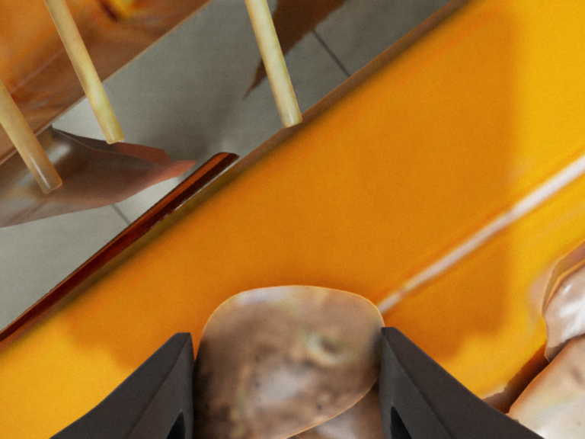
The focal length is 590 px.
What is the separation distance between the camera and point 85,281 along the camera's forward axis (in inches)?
5.62

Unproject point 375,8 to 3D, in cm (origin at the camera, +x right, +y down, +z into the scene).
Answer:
(11.7, -29.6, 83.3)

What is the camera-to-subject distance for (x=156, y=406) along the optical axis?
0.084 meters

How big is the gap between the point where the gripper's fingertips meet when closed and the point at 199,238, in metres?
0.039

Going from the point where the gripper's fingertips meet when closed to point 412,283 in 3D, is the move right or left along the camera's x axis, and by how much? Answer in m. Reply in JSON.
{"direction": "right", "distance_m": 0.030}

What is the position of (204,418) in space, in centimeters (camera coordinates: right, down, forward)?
(-1.6, 3.7, 11.1)

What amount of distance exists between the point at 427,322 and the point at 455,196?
0.102 feet

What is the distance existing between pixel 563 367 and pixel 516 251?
0.094 ft

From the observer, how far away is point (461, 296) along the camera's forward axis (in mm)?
143

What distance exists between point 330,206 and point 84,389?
0.074 metres

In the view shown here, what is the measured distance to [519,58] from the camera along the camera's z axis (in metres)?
0.135

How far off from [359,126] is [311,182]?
0.67 inches

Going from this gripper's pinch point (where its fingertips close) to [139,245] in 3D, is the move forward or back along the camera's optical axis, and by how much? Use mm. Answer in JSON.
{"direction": "forward", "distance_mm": 25}

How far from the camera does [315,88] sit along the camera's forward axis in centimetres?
84.7

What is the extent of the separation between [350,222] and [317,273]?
0.014 metres

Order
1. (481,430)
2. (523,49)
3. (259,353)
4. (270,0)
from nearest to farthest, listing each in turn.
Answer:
(481,430) < (259,353) < (523,49) < (270,0)

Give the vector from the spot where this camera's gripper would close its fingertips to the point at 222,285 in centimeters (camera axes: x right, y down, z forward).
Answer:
(-1.5, -1.1, 2.6)

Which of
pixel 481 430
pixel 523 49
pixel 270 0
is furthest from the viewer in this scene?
pixel 270 0

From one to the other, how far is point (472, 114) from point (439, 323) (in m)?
0.050

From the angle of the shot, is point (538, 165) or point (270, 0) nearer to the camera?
point (538, 165)

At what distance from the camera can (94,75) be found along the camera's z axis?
117 mm

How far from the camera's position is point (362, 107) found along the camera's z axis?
5.37 inches

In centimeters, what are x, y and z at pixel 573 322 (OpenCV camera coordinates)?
(6.6, 2.4, 13.9)

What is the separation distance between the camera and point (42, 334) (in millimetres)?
142

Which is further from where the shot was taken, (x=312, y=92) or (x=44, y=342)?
(x=312, y=92)

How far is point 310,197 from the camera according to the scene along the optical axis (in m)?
0.139

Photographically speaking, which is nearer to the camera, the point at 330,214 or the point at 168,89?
the point at 330,214
